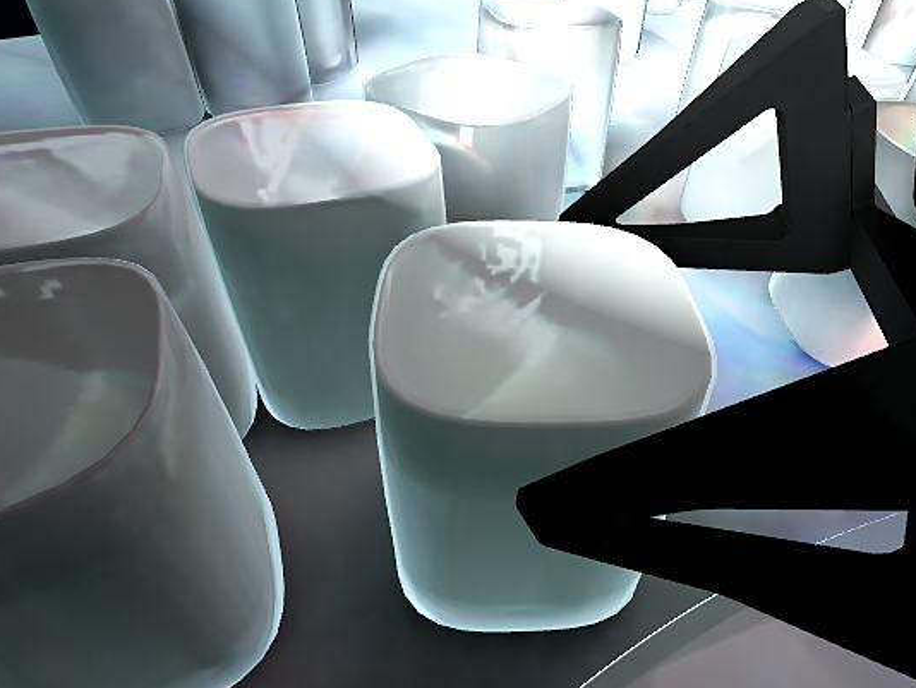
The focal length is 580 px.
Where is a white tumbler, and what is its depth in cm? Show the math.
Position in the image: (114, 14)
Edge pixels: (51, 58), (172, 14)
Apparent span = sqrt((172 - 51)^2 + (58 - 14)^2) = 129 px
True span: about 7.3 cm
Depth = focal length * true span / apparent span = 580 * 7.3 / 129 = 32.8 cm
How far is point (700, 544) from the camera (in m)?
0.097
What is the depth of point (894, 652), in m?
0.087
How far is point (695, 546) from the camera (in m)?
0.097
